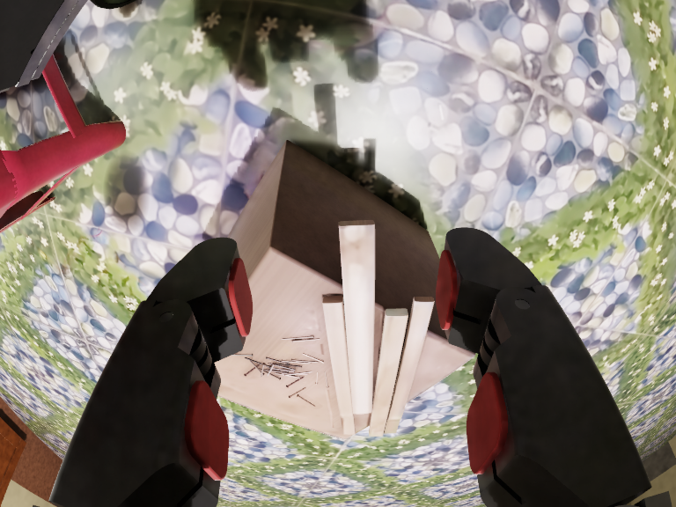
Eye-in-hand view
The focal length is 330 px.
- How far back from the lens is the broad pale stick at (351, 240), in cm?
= 22.3
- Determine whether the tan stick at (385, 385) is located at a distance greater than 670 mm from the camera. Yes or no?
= No
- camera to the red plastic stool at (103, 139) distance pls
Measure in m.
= 0.370
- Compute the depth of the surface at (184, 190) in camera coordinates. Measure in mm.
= 476
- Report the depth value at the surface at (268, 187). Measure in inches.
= 14.5
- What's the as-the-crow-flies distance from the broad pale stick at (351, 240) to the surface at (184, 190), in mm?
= 367
